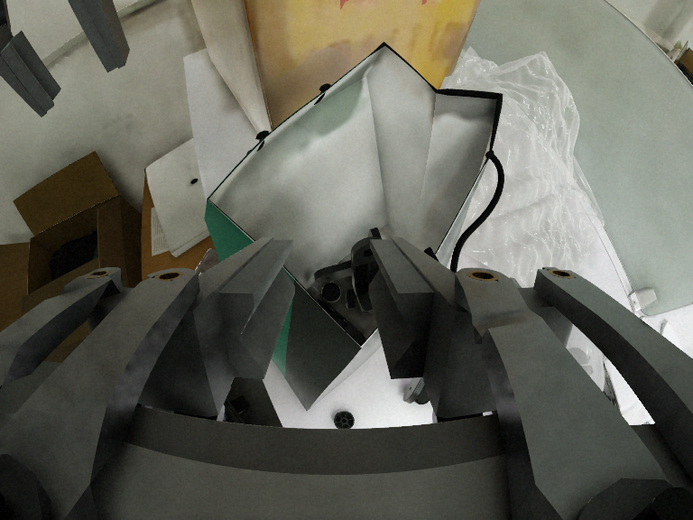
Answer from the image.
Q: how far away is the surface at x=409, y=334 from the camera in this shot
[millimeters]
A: 65
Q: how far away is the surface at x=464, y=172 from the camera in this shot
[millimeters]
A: 250
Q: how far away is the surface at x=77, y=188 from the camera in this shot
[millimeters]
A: 593
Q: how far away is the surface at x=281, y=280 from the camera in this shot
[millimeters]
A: 105
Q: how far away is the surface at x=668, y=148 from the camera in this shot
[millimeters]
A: 229
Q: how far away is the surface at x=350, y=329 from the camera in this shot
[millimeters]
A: 328
